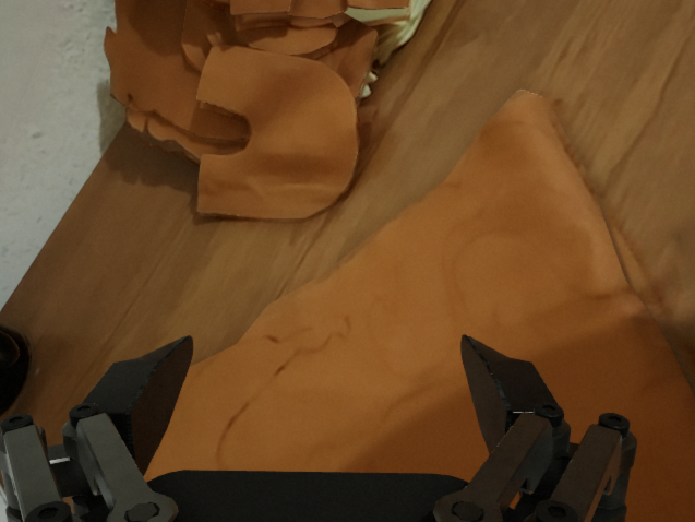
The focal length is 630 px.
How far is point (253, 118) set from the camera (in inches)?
14.48

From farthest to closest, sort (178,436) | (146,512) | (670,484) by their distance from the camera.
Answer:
1. (178,436)
2. (670,484)
3. (146,512)

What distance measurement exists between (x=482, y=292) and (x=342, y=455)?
0.330 feet

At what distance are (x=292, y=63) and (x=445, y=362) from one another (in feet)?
0.63

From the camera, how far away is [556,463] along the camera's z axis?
138 mm

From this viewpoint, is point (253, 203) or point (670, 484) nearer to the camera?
point (670, 484)

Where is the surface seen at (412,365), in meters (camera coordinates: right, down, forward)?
(0.030, 0.048, 0.293)

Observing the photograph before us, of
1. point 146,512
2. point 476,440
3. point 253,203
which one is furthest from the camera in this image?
point 253,203

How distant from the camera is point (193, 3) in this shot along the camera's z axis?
39.9 cm

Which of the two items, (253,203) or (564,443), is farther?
(253,203)

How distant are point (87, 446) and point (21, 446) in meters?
0.01

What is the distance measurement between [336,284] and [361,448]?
3.38 inches

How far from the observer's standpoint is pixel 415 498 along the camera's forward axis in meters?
0.11

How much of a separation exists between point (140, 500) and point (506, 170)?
0.24 meters

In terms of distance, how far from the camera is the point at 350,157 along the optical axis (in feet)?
1.16

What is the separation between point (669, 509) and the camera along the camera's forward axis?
22.2cm

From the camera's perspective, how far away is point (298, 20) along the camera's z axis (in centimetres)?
37.0

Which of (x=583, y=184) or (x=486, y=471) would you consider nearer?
(x=486, y=471)

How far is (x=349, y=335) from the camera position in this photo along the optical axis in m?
0.32

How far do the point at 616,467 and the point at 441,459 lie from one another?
0.496 feet

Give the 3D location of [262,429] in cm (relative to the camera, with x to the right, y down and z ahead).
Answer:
(-4.4, 8.6, 32.2)

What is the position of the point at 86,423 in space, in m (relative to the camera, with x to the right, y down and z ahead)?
(-0.052, 0.032, 0.126)

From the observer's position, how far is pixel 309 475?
0.394 ft
